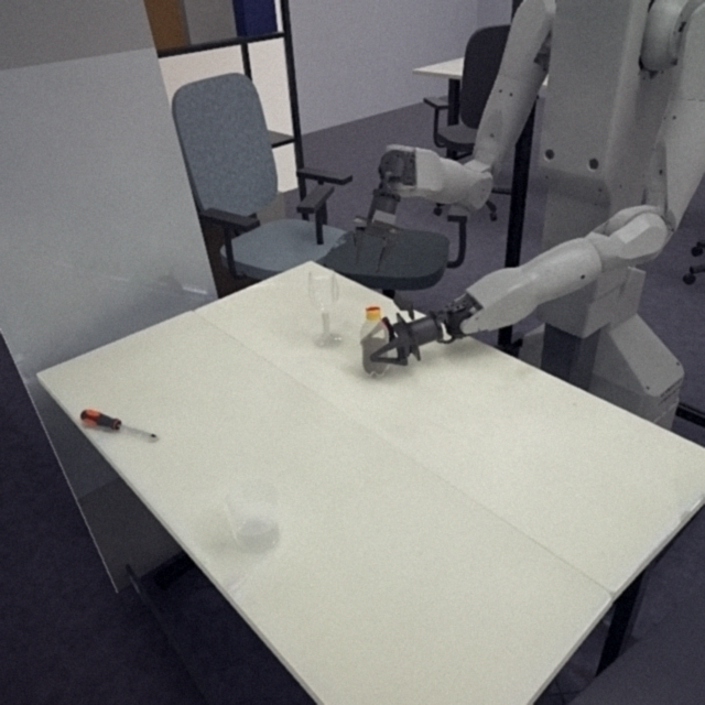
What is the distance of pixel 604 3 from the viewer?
128.9 cm

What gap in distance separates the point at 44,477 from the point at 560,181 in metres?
1.947

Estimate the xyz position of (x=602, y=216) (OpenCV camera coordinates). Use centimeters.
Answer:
(61.9, -33.8, 154.7)

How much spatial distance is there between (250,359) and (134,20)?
80.3 centimetres

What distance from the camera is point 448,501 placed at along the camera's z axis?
3.382 ft

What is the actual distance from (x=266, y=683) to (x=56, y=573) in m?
0.756

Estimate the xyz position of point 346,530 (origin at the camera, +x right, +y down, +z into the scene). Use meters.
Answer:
(-0.010, 0.283, 0.993)

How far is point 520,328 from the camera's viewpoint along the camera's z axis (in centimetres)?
287.8

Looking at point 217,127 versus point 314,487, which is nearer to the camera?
point 314,487

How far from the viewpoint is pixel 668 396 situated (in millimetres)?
1907

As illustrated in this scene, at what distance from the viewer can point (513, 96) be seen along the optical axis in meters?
1.573

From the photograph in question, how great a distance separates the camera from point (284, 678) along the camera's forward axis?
1563 millimetres

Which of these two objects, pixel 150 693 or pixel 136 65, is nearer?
pixel 136 65

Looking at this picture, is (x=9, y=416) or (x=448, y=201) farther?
(x=9, y=416)

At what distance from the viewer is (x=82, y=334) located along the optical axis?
151.8cm

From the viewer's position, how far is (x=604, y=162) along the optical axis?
1.425 m

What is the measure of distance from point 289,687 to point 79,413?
0.851 meters
